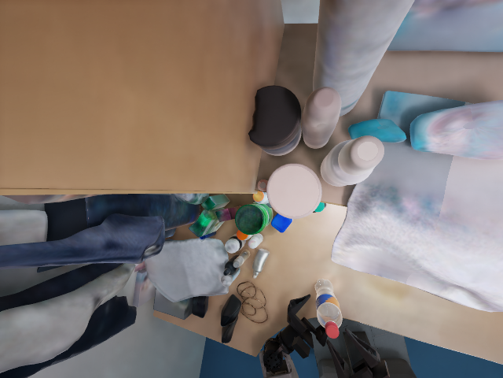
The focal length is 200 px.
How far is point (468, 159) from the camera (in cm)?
24.9
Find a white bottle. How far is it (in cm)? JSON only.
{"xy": [347, 170], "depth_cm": 17.7}
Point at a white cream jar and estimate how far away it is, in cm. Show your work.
Pixel: (295, 180)
Endpoints: (266, 190), (322, 190)
Apparent span = 322 - 266 = 56 px
Real span: about 6.8 cm
Depth = focal length * real span / apparent span = 200 * 6.8 / 56 = 24.3 cm
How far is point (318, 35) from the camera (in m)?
0.171
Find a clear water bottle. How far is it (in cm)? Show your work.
Pixel: (324, 304)
Endpoints: (316, 306), (337, 301)
Apparent span = sqrt((337 - 316)^2 + (306 - 301)^2) = 22 px
Real span: about 6.5 cm
Depth = focal length * real span / apparent span = 200 * 6.5 / 22 = 59.1 cm
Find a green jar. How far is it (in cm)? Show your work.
Pixel: (255, 224)
Endpoints: (235, 219), (268, 219)
Apparent span = 268 - 235 = 33 px
Real span: about 10.7 cm
Depth = focal length * real span / apparent span = 200 * 10.7 / 33 = 64.8 cm
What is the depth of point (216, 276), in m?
0.779
